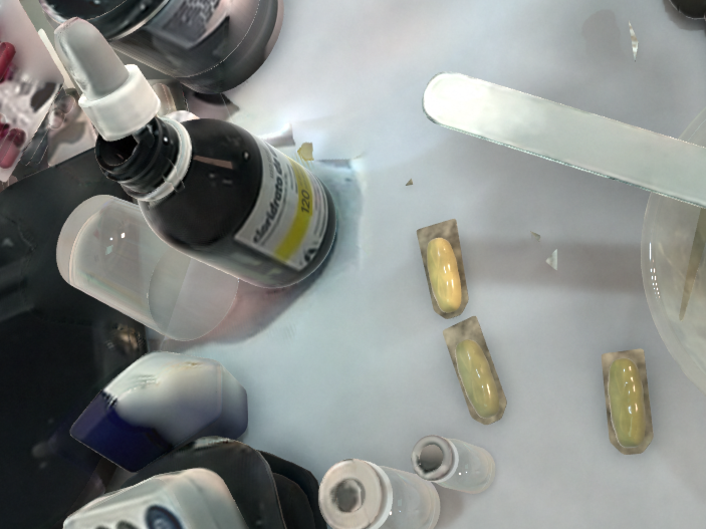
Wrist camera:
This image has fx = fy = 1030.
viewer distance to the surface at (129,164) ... 33 centimeters
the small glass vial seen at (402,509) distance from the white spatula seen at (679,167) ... 14 centimeters
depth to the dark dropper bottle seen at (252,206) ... 36 centimeters
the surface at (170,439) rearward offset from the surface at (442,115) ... 7 centimeters
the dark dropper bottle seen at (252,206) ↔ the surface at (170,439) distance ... 9 centimeters
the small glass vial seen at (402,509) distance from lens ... 33 centimeters
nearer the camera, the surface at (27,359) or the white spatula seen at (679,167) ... The white spatula seen at (679,167)
